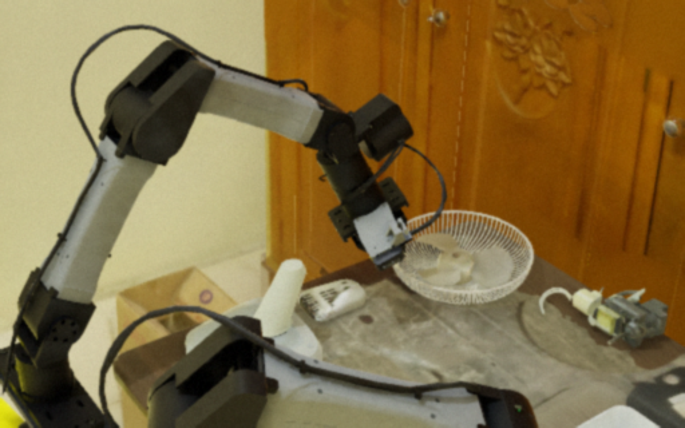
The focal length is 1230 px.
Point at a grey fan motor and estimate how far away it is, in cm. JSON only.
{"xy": [620, 323], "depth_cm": 164.9}
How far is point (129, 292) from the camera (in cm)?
233.1
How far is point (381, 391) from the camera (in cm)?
92.8
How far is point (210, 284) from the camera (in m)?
2.363
